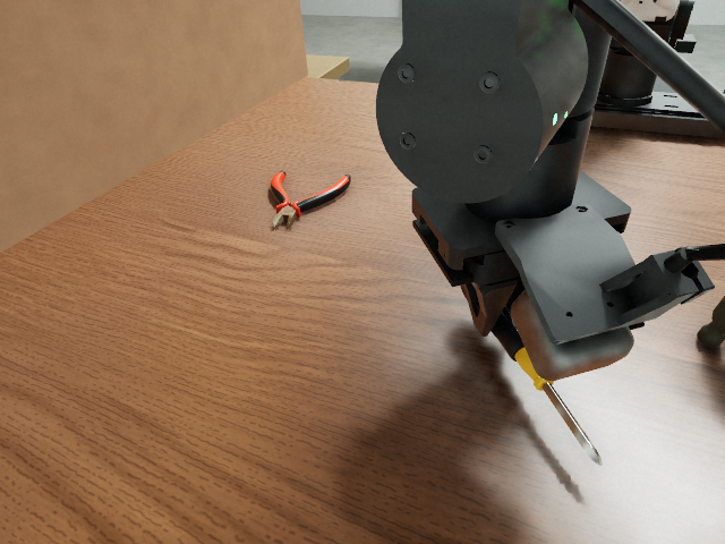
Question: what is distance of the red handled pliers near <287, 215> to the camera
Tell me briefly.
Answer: The distance between the lens and the red handled pliers near <287, 215> is 48cm.

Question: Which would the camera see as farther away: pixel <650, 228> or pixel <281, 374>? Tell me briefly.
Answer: As for pixel <650, 228> and pixel <281, 374>, the farther away is pixel <650, 228>.

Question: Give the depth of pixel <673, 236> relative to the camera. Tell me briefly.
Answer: The camera sees pixel <673, 236> at a depth of 43cm.

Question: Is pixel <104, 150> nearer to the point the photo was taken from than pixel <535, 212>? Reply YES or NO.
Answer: NO

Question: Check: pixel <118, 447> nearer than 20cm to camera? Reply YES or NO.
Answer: NO

